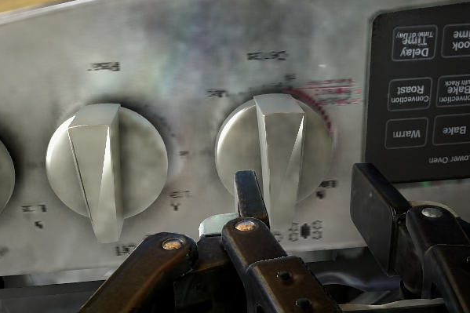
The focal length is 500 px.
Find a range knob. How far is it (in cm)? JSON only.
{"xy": [284, 123], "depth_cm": 18.8}
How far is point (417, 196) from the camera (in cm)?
24.2
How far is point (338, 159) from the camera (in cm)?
23.3
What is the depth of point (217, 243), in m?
0.129
